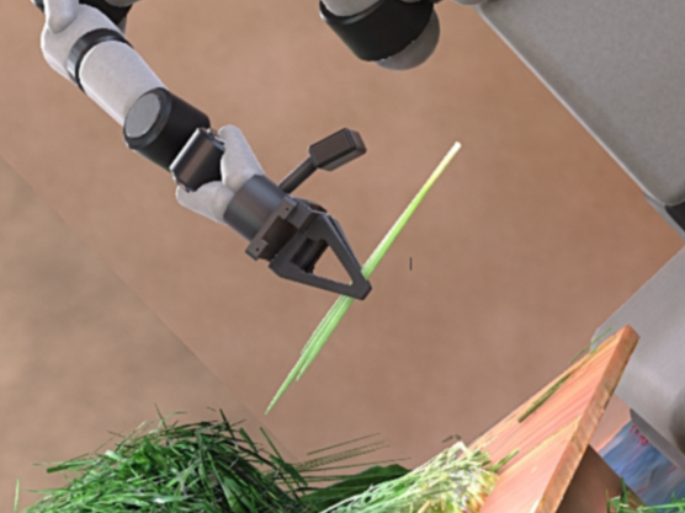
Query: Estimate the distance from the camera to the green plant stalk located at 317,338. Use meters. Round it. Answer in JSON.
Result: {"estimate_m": 4.2}
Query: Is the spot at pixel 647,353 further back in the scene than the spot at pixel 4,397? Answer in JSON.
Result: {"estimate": false}
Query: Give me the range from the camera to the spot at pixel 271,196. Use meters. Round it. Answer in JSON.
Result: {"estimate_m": 4.2}
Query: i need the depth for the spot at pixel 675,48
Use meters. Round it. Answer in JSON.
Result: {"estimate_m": 4.4}
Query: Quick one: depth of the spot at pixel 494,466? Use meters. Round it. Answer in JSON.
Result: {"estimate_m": 4.2}
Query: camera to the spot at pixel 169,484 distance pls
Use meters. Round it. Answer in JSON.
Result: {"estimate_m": 4.7}
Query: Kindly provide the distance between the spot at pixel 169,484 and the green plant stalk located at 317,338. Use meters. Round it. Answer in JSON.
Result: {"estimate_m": 0.6}
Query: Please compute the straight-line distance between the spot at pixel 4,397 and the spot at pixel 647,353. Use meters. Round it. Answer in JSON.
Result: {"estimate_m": 1.4}
